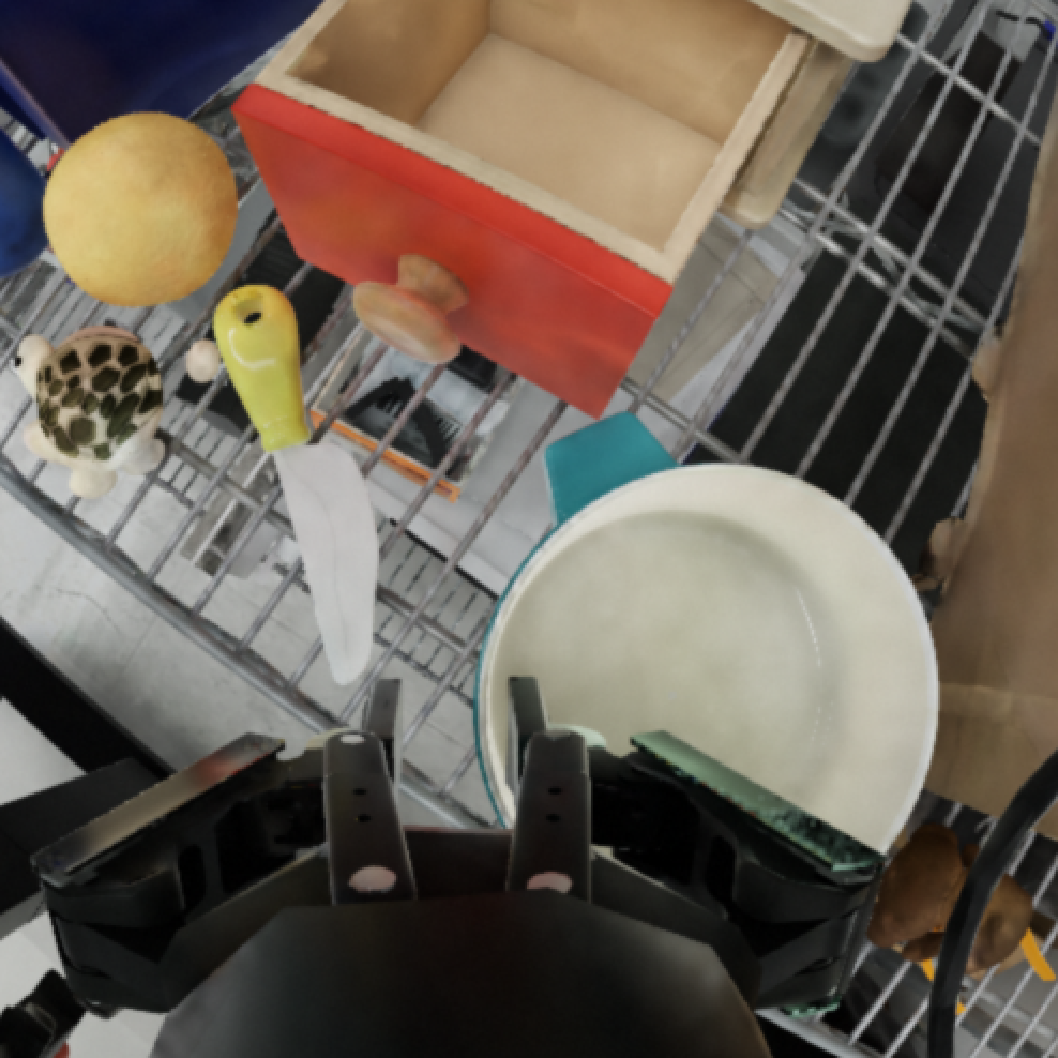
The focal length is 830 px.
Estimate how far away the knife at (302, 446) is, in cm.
26.7
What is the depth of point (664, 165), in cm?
26.6
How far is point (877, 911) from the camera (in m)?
0.241
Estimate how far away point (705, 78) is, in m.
0.237
